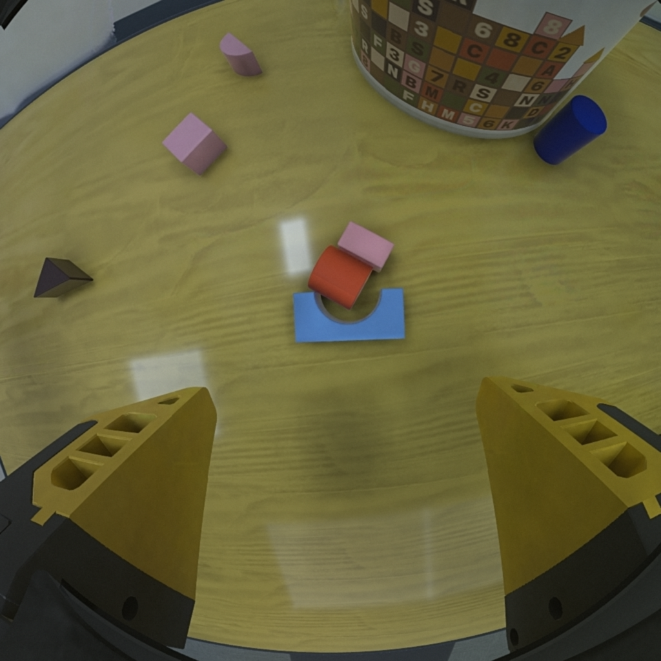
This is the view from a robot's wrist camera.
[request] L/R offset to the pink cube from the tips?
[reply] Left: 94 mm
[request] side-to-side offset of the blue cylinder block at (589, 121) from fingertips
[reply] Right: 147 mm
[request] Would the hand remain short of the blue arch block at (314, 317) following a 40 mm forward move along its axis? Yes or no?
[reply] Yes
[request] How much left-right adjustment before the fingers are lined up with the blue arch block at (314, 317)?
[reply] Left: 14 mm
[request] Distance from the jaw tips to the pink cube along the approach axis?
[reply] About 149 mm
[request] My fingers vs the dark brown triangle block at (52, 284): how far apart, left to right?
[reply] Left: 226 mm
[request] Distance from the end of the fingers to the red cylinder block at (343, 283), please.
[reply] About 97 mm
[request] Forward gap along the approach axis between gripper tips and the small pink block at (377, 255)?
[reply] About 102 mm
